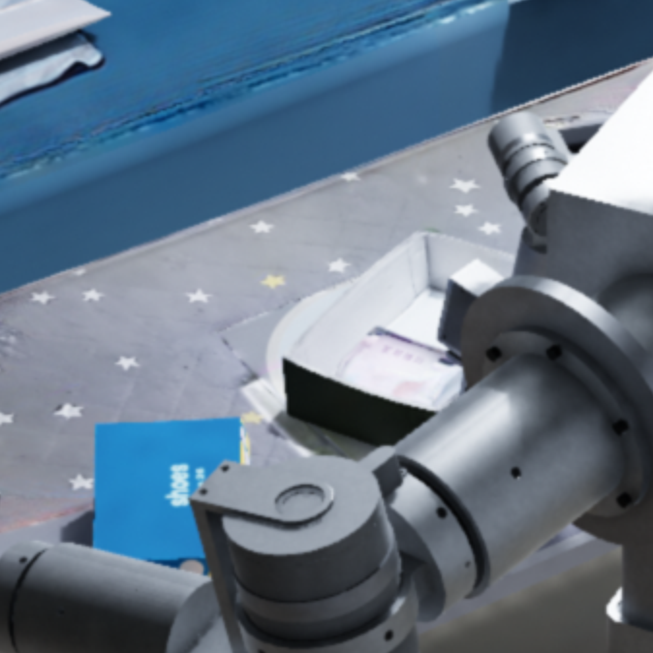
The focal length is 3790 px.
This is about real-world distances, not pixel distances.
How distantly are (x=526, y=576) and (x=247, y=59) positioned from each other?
5.140ft

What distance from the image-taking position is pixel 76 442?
12.563 feet

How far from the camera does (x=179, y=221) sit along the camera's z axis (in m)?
5.01

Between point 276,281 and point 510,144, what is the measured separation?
1.870 ft

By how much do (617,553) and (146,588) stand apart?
2.22 meters

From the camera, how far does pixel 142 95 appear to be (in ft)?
16.38

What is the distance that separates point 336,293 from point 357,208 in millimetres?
170

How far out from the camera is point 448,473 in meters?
2.59

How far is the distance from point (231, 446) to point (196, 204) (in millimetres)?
1391

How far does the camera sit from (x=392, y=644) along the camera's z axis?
2.55 m

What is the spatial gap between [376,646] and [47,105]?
252.0 cm

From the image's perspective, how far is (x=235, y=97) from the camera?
5.00m

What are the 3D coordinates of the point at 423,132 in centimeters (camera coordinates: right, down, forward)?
(13.3, -26.5, 519.7)

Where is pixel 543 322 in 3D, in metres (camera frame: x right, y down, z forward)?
(0.153, -0.003, 2.668)

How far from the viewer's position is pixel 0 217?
4829 millimetres

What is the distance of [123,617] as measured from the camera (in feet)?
8.77

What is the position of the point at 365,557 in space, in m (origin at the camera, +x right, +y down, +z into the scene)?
(0.026, 0.153, 2.516)

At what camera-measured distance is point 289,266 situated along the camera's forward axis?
13.405 ft
